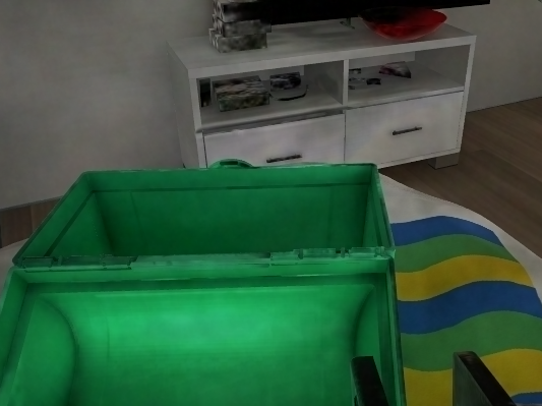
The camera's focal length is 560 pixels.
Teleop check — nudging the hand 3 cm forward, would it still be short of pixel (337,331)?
Yes.
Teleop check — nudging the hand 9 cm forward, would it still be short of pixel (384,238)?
No.
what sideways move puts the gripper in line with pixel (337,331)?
Left 2 cm.
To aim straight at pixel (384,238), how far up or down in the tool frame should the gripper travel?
Up 3 cm.
